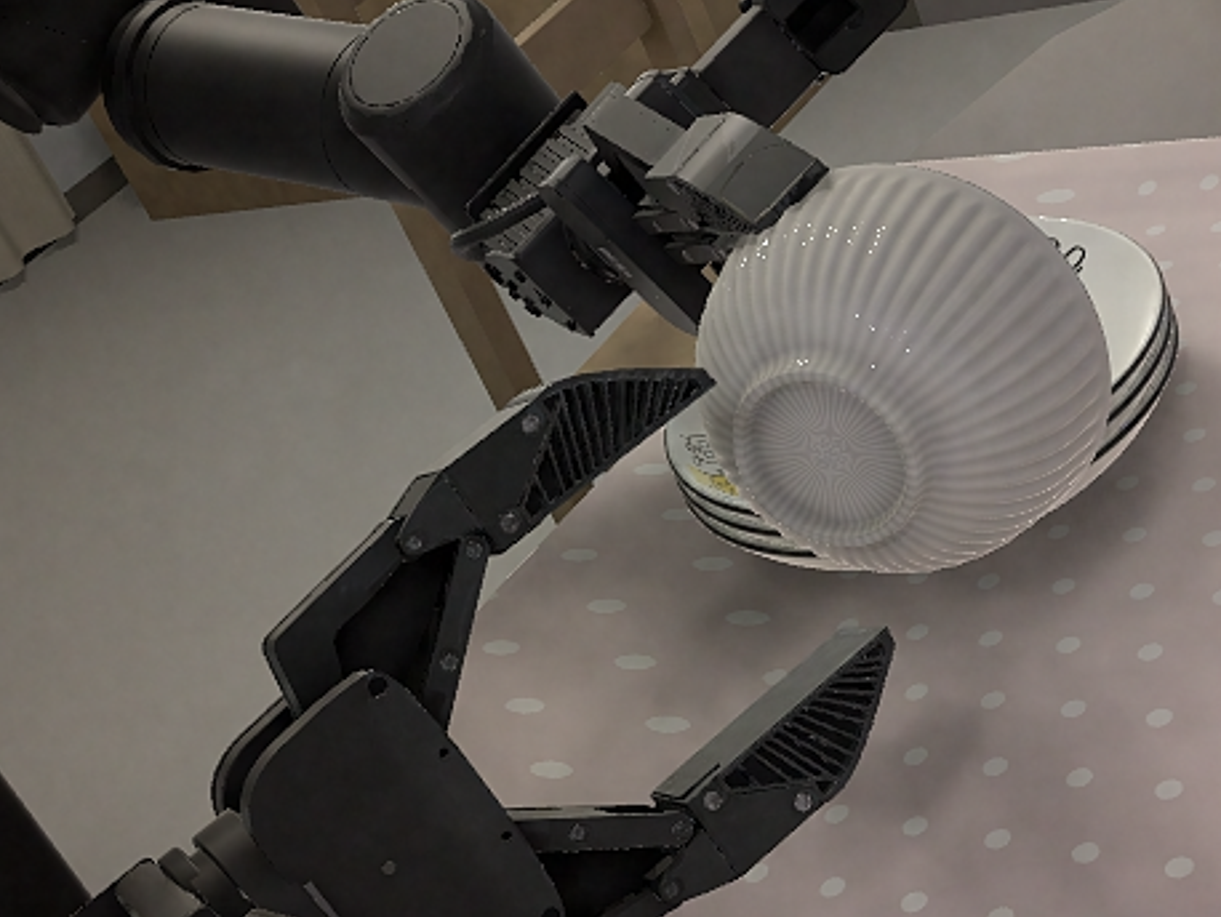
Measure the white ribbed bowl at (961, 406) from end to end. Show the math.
Physical span: about 10.8 cm
Edges: (735, 490), (1061, 253)
Span in the image = sqrt((1061 - 735)^2 + (490 - 253)^2) = 403 px
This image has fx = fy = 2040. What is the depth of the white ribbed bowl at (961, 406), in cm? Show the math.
Depth = focal length * physical span / span in the image = 2040 * 10.8 / 403 = 54.7 cm
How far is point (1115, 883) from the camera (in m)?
0.617
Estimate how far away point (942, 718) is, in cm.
71.0
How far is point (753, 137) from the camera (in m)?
0.576
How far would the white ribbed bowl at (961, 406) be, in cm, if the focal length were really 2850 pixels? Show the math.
Depth = focal length * physical span / span in the image = 2850 * 10.8 / 403 = 76.4 cm
